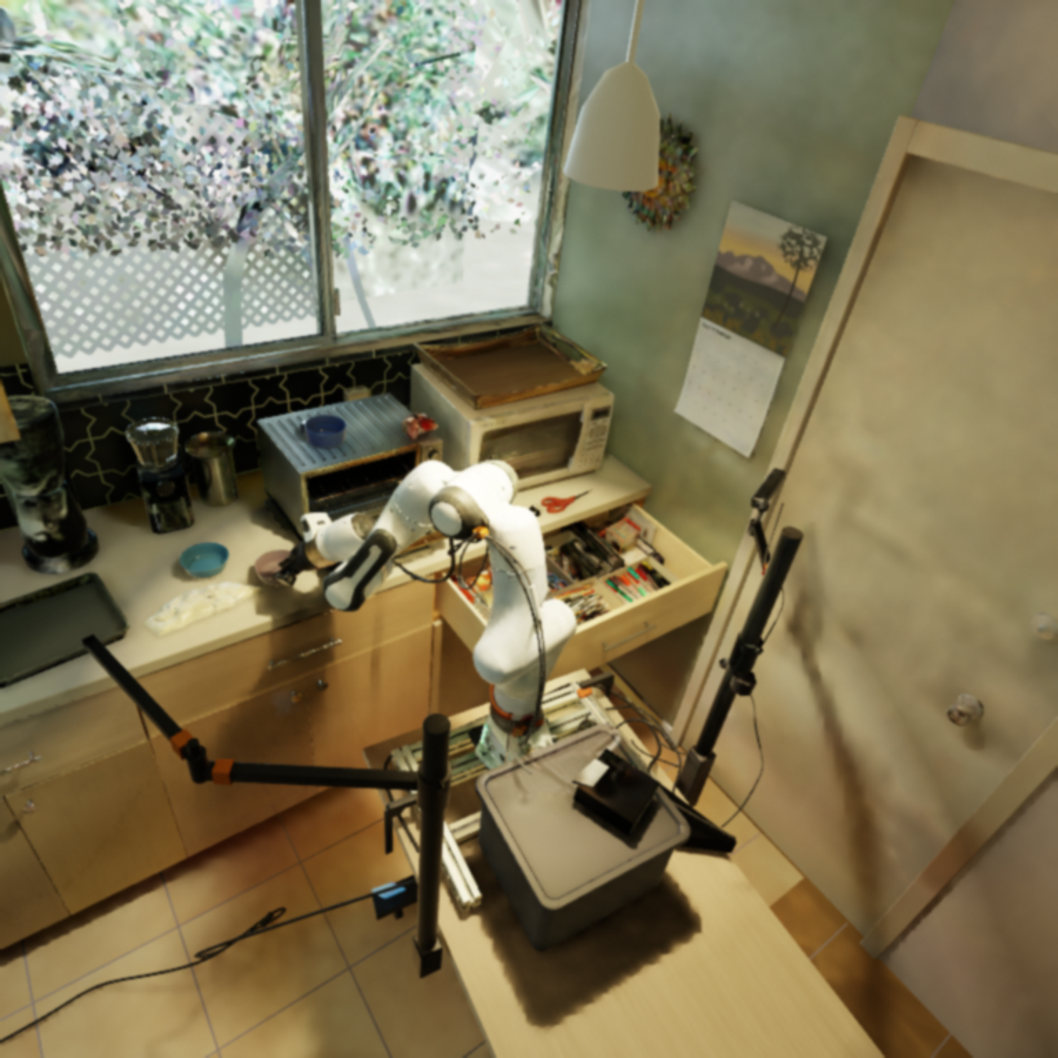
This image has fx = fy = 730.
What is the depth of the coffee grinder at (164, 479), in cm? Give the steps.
Actual span ~ 30.6 cm
Edge pixels: (148, 418), (178, 530)
Span in the image = sqrt((178 - 148)**2 + (530 - 418)**2) = 116 px
Distance from the camera = focal length * actual span / span in the image = 730 * 30.6 / 116 = 192.6 cm
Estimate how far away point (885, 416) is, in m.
1.755
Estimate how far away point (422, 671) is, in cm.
230.0
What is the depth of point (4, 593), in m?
1.779
